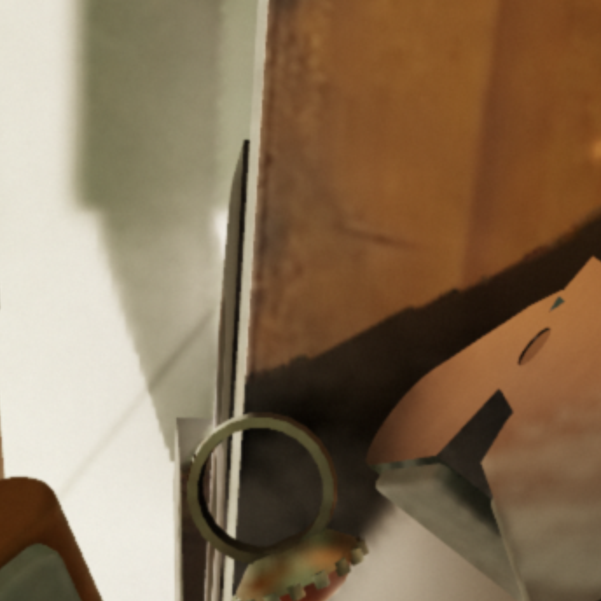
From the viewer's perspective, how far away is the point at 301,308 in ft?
0.644

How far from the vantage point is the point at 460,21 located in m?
0.184

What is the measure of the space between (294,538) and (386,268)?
0.137ft

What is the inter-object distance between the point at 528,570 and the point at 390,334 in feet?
0.321

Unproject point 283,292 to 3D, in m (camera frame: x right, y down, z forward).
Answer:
(-0.002, -0.001, 0.195)

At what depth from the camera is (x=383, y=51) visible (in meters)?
0.184

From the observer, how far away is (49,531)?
169mm

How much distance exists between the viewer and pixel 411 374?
0.662ft

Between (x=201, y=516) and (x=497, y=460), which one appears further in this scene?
(x=201, y=516)

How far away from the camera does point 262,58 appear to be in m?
0.186

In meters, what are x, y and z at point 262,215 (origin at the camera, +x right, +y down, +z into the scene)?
(-0.005, -0.012, 0.191)

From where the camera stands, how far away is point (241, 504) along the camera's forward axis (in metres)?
0.207

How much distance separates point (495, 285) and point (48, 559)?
7.6 centimetres

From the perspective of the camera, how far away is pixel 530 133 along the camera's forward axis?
0.190 meters

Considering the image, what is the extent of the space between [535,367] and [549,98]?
6.5 cm
